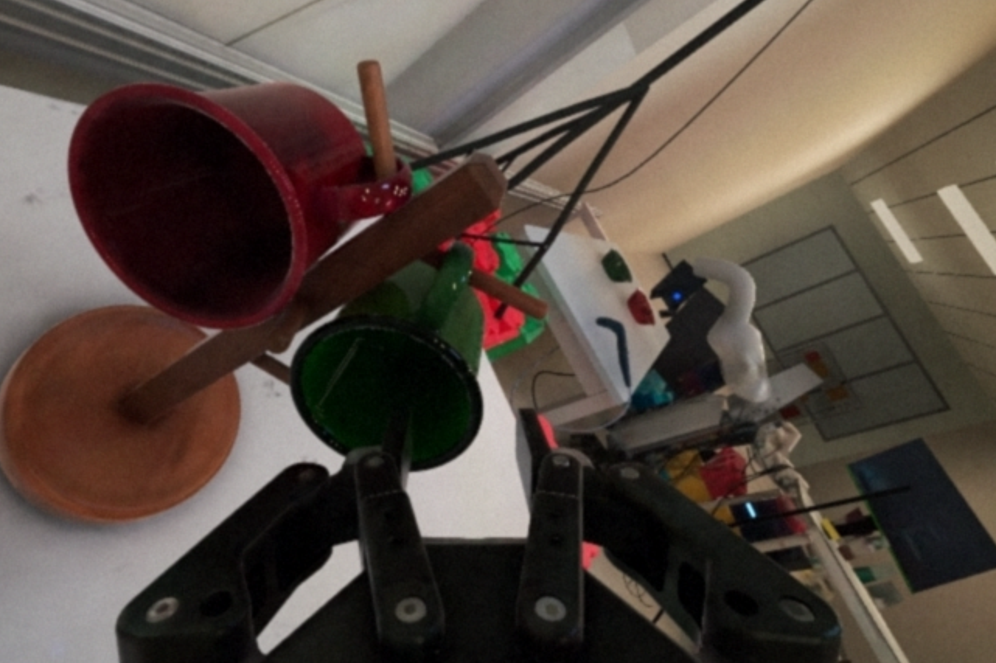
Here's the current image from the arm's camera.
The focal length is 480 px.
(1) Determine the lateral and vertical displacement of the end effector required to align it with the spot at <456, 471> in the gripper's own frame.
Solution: In the gripper frame, pointing the fingers straight at the spot at <456, 471> calls for a shift of 0.3 centimetres to the right and 25.2 centimetres down.
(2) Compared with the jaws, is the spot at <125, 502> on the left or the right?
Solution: Left, judging by the image.
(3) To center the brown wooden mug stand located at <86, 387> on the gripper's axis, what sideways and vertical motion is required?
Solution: To center the brown wooden mug stand located at <86, 387> on the tool axis, the gripper moves 23.8 centimetres to the left and 3.0 centimetres down.
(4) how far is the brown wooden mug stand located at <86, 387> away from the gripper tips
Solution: 26.5 centimetres in a straight line.
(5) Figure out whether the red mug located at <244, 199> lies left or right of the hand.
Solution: Easy: left.
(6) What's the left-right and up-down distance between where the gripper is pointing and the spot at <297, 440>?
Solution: Shift 14.6 centimetres to the left and 13.2 centimetres down.
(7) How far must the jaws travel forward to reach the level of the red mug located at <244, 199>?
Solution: That'd be 10.3 centimetres.
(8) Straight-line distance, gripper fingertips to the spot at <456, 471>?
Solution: Distance is 44.9 centimetres.
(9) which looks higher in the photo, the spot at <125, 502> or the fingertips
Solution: In the photo, the fingertips appear higher than the spot at <125, 502>.
